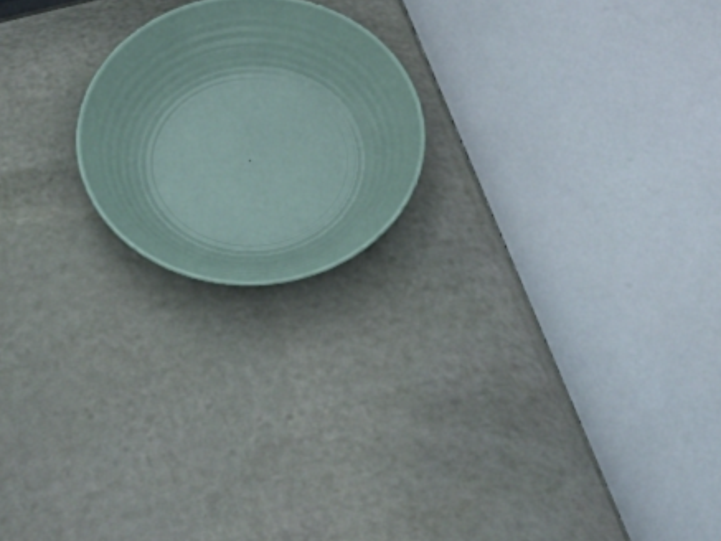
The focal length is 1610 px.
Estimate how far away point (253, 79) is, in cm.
94.7
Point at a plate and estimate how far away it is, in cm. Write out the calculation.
Position in the image: (240, 183)
Edges: (75, 139), (425, 139)
Apparent span = 425 − 75 = 350 px
Actual span ≈ 19.5 cm
Depth = focal length × actual span / apparent span = 1610 × 19.5 / 350 = 89.7 cm
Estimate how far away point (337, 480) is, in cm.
83.9
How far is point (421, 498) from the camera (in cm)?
83.3
